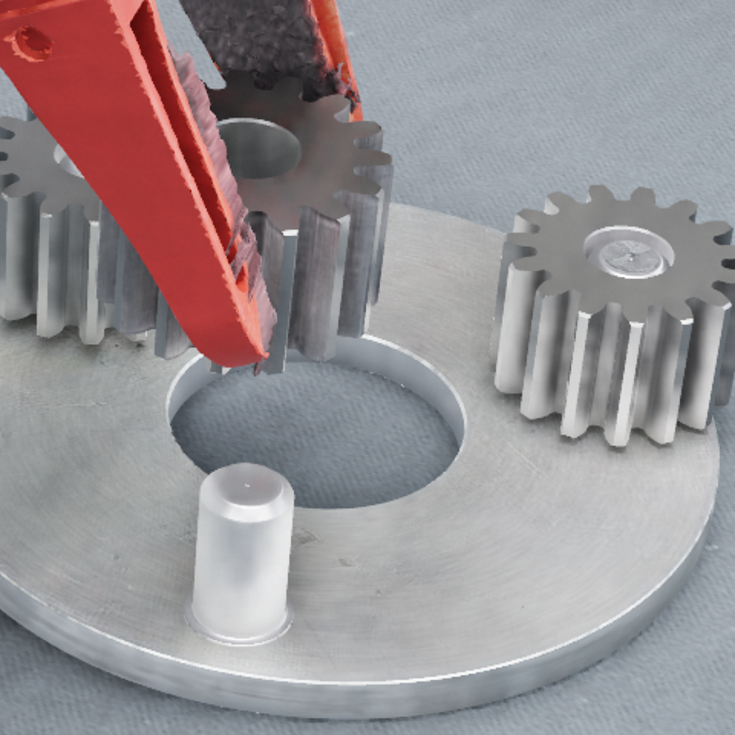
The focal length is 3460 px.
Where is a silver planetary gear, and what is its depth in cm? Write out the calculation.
Position in the image: (547, 277)
Opposite edges: (606, 439), (624, 200)
Apparent size = √((624 − 606)² + (439 − 200)²) = 240 px
Actual size ≈ 4.3 cm
Depth = focal length × actual size / apparent size = 3460 × 4.3 / 240 = 62.0 cm
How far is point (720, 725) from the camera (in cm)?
54.3
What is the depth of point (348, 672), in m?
0.535
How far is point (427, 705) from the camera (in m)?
0.539
